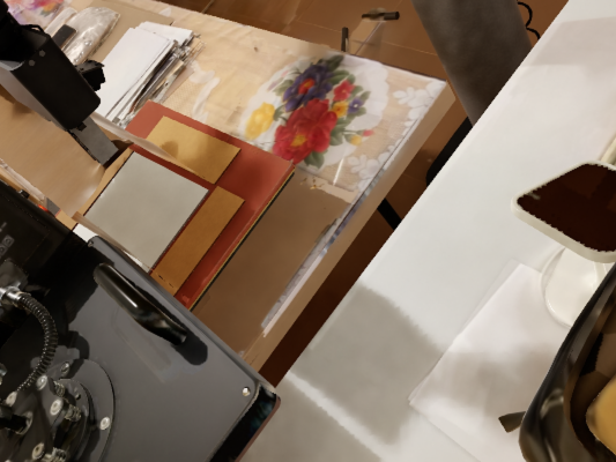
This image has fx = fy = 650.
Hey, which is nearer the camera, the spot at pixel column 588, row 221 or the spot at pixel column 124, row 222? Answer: the spot at pixel column 588, row 221
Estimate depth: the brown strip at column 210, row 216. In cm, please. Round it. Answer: 89 centimetres
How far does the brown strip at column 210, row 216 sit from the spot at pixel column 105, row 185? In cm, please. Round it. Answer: 26 centimetres
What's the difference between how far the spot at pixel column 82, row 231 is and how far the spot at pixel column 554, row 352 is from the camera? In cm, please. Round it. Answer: 31 centimetres
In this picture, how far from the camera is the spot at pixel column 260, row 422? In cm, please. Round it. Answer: 63 centimetres
